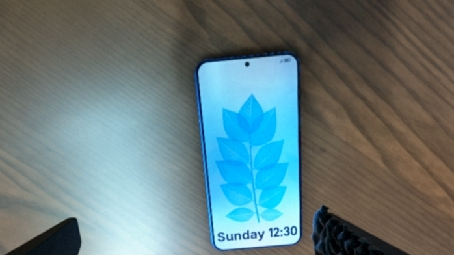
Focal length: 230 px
Prompt: How far would the fingers have to move in a straight line to touch the phone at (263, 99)?
A. 5.6 centimetres B. 10.7 centimetres
Response: B.

Prompt: With respect to the gripper, is the surface at (114, 196) located on the left or on the right?
A. left B. right
Response: A.

Prompt: How far off are the gripper fingertips from the surface at (450, 6)?
A. 23.6 centimetres B. 80.7 centimetres C. 35.6 centimetres D. 53.6 centimetres
Response: A.

Prompt: Going 3.8 centimetres along the direction the fingers point: short of the surface at (114, 196) still?
A. No B. Yes
Response: B.

